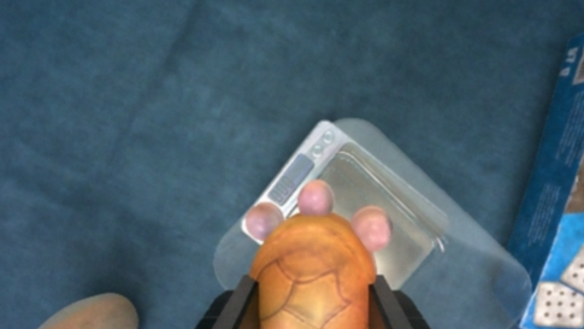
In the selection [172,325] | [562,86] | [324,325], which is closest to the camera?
[324,325]

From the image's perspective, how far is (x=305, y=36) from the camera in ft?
0.64

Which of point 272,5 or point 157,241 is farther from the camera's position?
point 157,241

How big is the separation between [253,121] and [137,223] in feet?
0.40

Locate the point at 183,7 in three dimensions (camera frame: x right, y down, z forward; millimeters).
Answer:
(-80, -119, 203)

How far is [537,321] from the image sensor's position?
15.6cm

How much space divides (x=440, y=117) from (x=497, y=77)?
0.05m

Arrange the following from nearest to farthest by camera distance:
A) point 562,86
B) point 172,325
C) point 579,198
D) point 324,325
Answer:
point 324,325 → point 579,198 → point 562,86 → point 172,325

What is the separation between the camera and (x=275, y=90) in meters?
0.20

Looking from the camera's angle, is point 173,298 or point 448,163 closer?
point 448,163

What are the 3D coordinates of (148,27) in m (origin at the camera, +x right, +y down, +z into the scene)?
(-0.107, -0.105, 0.206)

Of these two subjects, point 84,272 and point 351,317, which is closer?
point 351,317

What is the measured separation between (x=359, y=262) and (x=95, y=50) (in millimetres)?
242

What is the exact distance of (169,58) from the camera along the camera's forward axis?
207 mm

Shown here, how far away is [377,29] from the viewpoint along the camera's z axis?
7.51 inches

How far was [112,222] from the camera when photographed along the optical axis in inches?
8.76

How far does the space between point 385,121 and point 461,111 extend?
0.194 ft

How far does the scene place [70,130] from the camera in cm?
21.9

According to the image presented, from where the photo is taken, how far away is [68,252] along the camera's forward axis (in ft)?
0.75

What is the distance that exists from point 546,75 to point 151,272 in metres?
0.34

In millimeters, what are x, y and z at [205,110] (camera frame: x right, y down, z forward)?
(-65, -43, 208)

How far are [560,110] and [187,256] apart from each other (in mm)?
299

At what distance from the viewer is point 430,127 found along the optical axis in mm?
193
